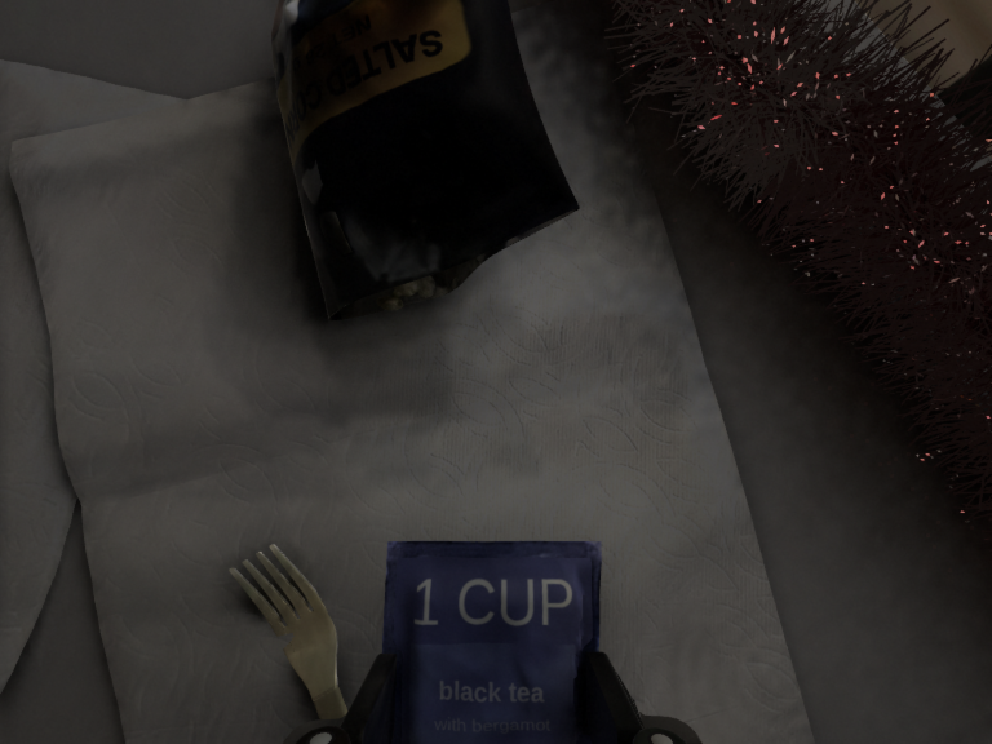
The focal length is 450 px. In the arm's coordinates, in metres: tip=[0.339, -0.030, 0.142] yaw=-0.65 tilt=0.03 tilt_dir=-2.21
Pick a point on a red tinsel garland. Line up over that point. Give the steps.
Red tinsel garland: at (793, 119)
Where the gripper would land: (493, 610)
Error right in the image ~ 0.130 m
Error up in the image ~ 0.209 m
Image right, in the arm's axes = (cos(yaw), sin(yaw)) = (cos(-0.65), sin(-0.65)) = (0.796, -0.605)
Image up, in the arm's axes = (-sin(yaw), cos(yaw)) = (0.605, 0.796)
Move = error right * image right + error up * image up = 0.130 * (0.796, -0.605) + 0.209 * (0.605, 0.796) = (0.230, 0.088) m
Goal = tip + move = (0.339, -0.030) + (0.230, 0.088) = (0.569, 0.058) m
Distance to move = sqrt(0.230**2 + 0.088**2) = 0.246 m
Already lined up (within 0.02 m)? 0.246 >= 0.02, so no
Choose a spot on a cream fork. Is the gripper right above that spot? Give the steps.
Cream fork: at (314, 636)
Where the gripper would land: (493, 610)
Error right in the image ~ -0.076 m
Error up in the image ~ -0.010 m
Image right, in the arm's axes = (cos(yaw), sin(yaw)) = (cos(-0.65), sin(-0.65)) = (0.796, -0.605)
Image up, in the arm's axes = (-sin(yaw), cos(yaw)) = (0.605, 0.796)
Move = error right * image right + error up * image up = -0.076 * (0.796, -0.605) + (-0.010) * (0.605, 0.796) = (-0.067, 0.038) m
Goal = tip + move = (0.339, -0.030) + (-0.067, 0.038) = (0.272, 0.008) m
Distance to move = sqrt((-0.067)**2 + 0.038**2) = 0.077 m
Lined up (within 0.02 m)? 0.077 >= 0.02, so no
